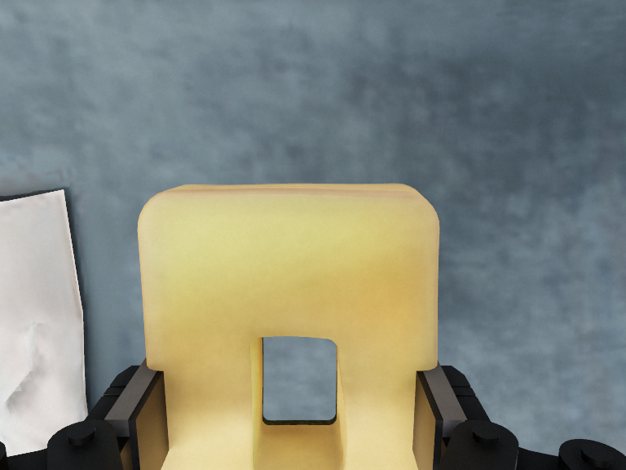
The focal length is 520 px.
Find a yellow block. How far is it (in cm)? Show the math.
Location: (300, 246)
Edge pixels: (144, 326), (437, 326)
Span in the image = 437 - 144 = 293 px
Physical span ≈ 7.1 cm
Distance = focal length * physical span / span in the image = 520 * 7.1 / 293 = 12.6 cm
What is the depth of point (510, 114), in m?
0.223
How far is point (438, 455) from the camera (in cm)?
10.9
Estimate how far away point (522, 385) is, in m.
0.252
